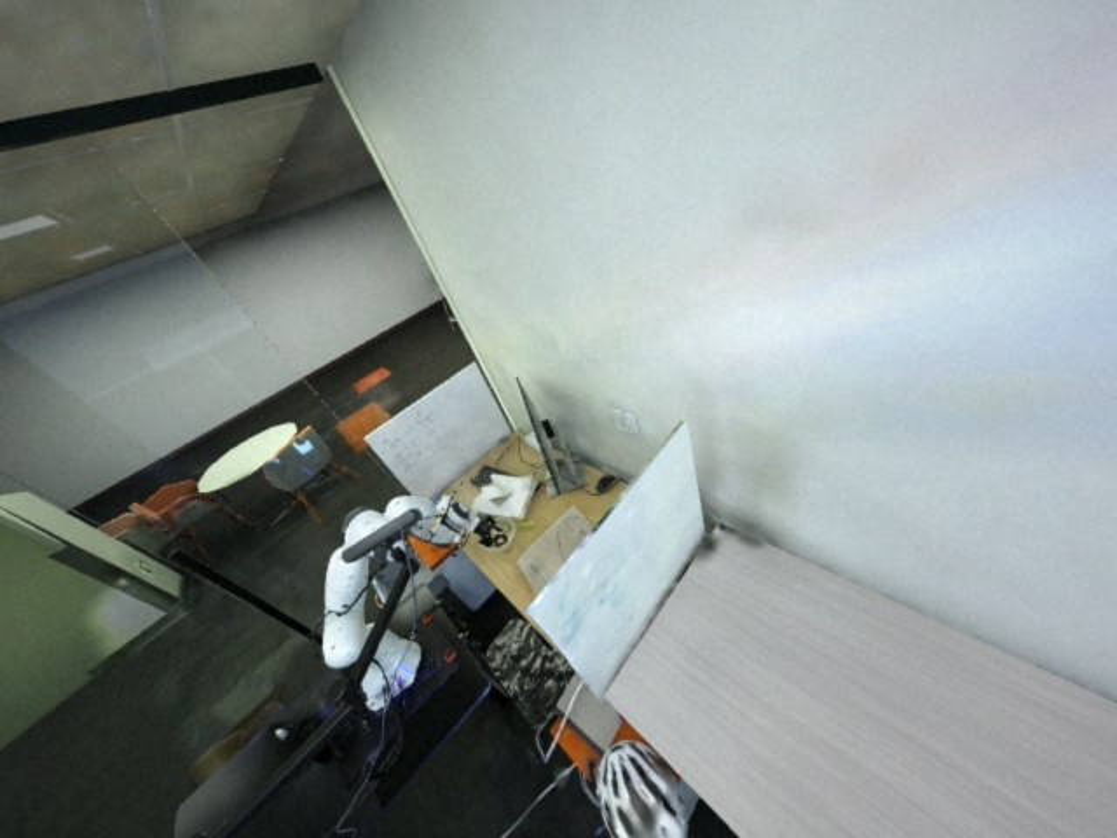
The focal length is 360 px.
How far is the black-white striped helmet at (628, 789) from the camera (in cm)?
98.6
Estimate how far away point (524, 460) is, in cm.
213.6
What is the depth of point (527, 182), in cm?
111.4
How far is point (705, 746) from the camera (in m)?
0.96
